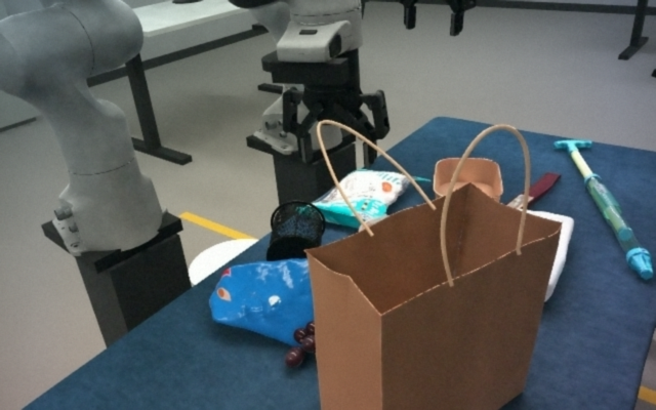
Compute the depth of point (135, 359) in camera coordinates.
=> 0.736 metres.
Compute the depth of point (230, 382) in camera coordinates.
=> 0.688 metres.
Compute the depth of the brown paper bag near (399, 356) in camera coordinates.
=> 0.451 metres.
Compute the depth of the dark red grapes near (309, 333) in camera coordinates.
=> 0.703 metres.
Compute the depth of the black mesh pen holder near (287, 250) in camera coordinates.
=> 0.836 metres.
Compute the depth of point (127, 153) in camera coordinates.
=> 0.913 metres.
